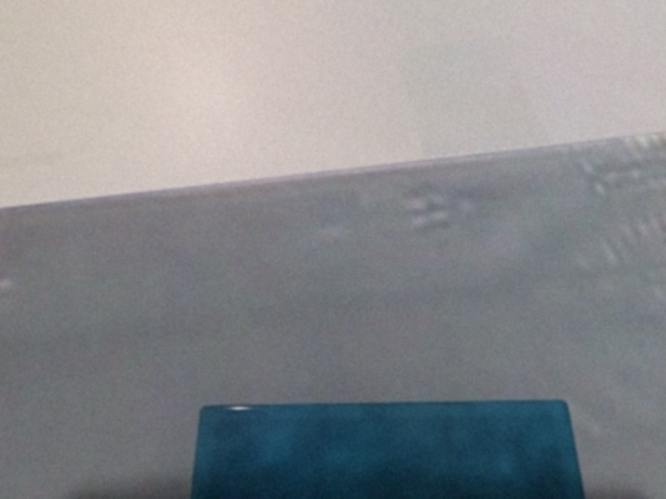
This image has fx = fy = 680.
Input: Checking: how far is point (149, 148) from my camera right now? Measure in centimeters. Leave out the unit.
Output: 22.1
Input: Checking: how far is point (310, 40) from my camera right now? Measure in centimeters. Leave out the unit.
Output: 24.8
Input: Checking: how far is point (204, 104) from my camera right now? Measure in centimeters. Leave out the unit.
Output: 23.2
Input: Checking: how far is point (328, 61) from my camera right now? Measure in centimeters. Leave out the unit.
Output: 24.2
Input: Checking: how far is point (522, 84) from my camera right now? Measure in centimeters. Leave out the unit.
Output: 23.1
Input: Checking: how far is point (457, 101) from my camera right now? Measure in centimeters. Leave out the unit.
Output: 22.8
